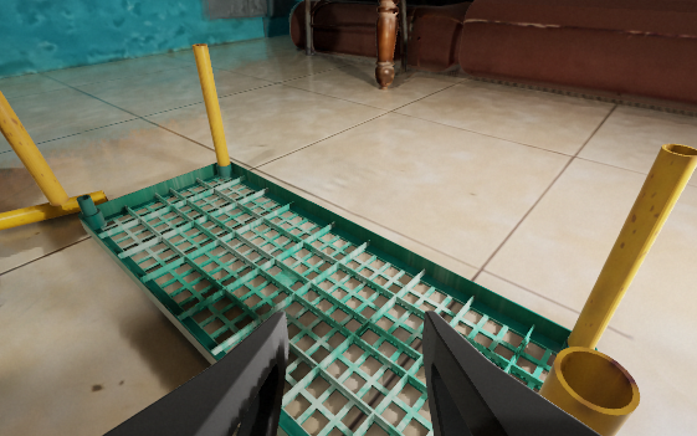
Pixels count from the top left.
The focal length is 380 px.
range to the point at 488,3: 42.5 in
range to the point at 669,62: 34.3 in
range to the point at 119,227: 19.3 in
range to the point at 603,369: 4.1 in
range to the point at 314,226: 19.7 in
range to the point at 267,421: 3.7 in
